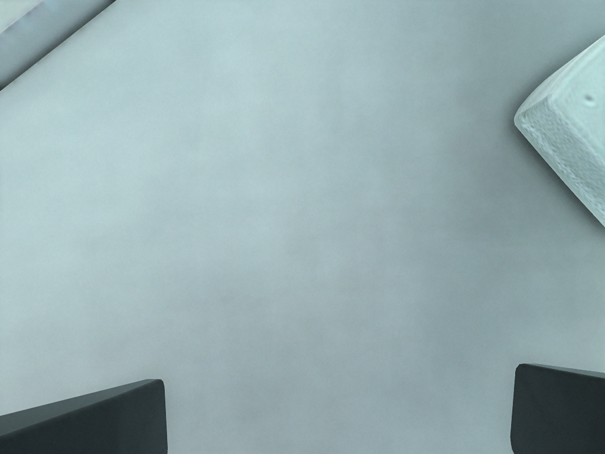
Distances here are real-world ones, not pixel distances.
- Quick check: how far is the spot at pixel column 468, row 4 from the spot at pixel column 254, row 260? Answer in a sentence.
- From the spot at pixel column 468, row 4 to the spot at pixel column 254, row 260 it is 0.097 metres.
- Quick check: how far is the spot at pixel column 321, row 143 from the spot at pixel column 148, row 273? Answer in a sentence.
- From the spot at pixel column 321, row 143 to the spot at pixel column 148, row 273 it is 0.061 metres.
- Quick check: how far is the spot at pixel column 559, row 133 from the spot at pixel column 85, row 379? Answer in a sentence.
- From the spot at pixel column 559, row 133 to the spot at pixel column 85, row 379 it is 0.139 metres.
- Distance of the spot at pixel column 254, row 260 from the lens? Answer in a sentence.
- The camera's distance to the spot at pixel column 254, row 260 comes out to 0.117 metres.
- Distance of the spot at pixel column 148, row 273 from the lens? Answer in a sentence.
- The camera sees the spot at pixel column 148, row 273 at a depth of 0.117 metres.
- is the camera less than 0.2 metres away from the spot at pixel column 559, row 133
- Yes.
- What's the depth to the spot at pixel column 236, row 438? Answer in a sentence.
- The distance from the camera to the spot at pixel column 236, row 438 is 0.113 metres.
